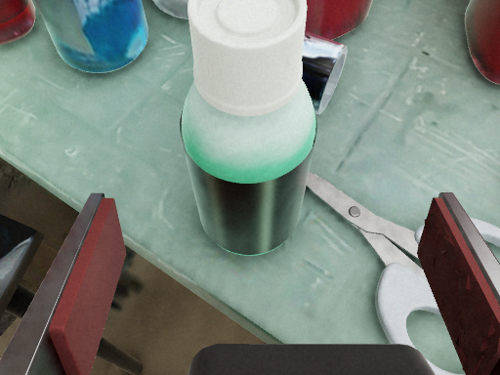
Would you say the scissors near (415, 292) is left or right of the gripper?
right
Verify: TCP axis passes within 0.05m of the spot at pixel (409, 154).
no
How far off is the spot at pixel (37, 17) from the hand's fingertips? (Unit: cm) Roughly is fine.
23cm
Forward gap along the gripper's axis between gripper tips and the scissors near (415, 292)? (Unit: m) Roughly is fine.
0.03m
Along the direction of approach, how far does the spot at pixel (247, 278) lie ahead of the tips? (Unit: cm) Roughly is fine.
4cm
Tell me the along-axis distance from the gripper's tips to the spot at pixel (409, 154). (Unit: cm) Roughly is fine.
10cm
